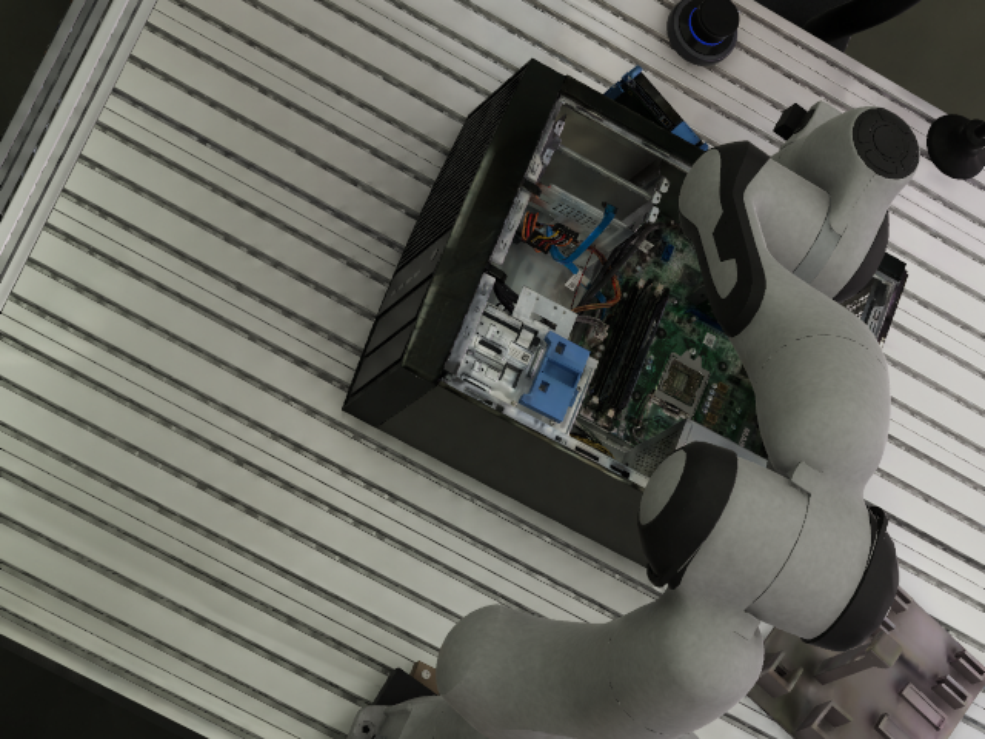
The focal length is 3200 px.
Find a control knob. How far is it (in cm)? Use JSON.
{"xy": [711, 37], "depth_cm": 339.7}
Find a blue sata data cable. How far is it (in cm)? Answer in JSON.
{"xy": [607, 216], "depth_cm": 310.5}
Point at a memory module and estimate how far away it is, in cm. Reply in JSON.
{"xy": [614, 365], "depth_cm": 325.5}
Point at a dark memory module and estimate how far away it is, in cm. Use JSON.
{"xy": [651, 328], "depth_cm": 327.6}
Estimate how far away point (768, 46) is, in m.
3.465
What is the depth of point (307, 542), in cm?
313.9
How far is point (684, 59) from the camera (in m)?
3.419
